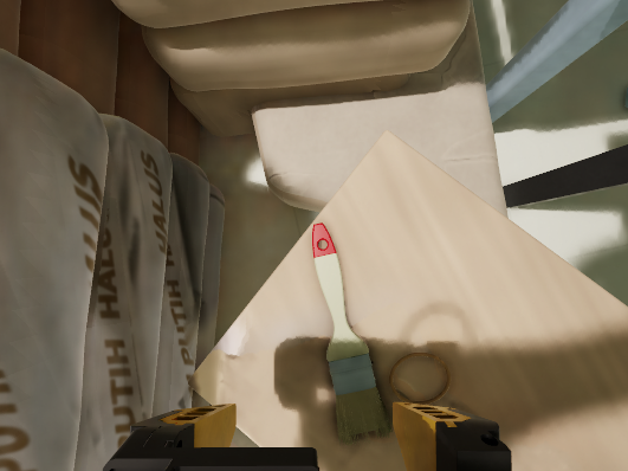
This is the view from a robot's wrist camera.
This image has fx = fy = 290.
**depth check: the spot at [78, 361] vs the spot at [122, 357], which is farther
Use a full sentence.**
For the spot at [78, 361] versus the spot at [122, 357], the deeper object is the spot at [122, 357].

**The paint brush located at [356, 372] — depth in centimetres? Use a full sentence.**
In this image, the depth of the paint brush located at [356, 372] is roughly 25.5 centimetres.

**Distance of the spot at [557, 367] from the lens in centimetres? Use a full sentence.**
Measured from the camera, the spot at [557, 367] is 25.7 centimetres away.

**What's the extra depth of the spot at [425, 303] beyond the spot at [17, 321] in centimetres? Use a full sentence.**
The depth offset of the spot at [425, 303] relative to the spot at [17, 321] is 9.6 centimetres.

